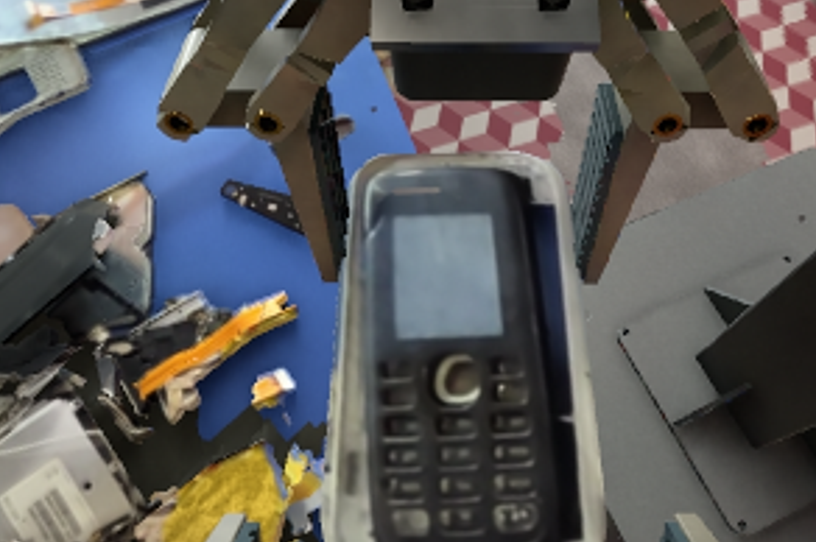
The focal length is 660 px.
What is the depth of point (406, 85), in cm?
9.0
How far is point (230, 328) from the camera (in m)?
0.283
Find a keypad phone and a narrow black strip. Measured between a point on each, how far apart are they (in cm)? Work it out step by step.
Keypad phone: at (512, 459), depth ≈ 16.0 cm
Narrow black strip: at (252, 196), depth ≈ 32.4 cm
Offset across the image ≈ 13.5 cm
Depth offset = 32.4 − 16.0 = 16.4 cm
Total distance = √(offset across the image² + depth offset²) = √(13.5² + 16.4²) = 21.2 cm
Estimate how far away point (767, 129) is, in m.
0.136
